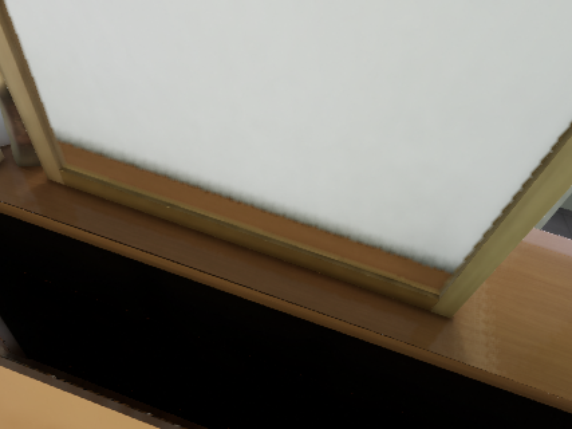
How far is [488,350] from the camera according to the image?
2.212 ft

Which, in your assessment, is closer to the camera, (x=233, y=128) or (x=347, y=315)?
(x=233, y=128)

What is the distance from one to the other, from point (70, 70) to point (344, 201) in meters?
0.505

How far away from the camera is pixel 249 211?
28.04 inches

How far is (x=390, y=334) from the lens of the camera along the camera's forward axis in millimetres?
670

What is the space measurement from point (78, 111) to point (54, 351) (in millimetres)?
958

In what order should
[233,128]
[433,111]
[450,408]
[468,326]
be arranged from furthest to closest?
[450,408]
[468,326]
[233,128]
[433,111]

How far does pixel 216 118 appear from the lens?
0.592 metres

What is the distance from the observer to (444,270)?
2.137 ft

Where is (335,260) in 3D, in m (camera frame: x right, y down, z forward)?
(0.099, 0.092, 0.725)

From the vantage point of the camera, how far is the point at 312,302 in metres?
0.698

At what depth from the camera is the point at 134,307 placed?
0.906 metres

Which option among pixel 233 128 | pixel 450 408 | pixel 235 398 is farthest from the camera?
pixel 235 398

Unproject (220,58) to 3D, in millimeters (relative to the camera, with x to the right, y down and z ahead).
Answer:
(-92, -219, 520)

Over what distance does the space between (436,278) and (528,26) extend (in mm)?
433

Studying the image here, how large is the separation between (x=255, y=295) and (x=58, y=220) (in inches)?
16.71

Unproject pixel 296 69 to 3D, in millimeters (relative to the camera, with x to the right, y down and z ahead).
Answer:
(15, -196, 494)

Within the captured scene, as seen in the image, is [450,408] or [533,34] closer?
[533,34]

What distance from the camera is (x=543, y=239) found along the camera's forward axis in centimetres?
95.3

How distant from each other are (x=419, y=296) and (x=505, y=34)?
0.475m

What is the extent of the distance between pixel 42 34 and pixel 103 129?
166 mm

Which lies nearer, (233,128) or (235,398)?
(233,128)

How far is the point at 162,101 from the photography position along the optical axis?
60.4 centimetres
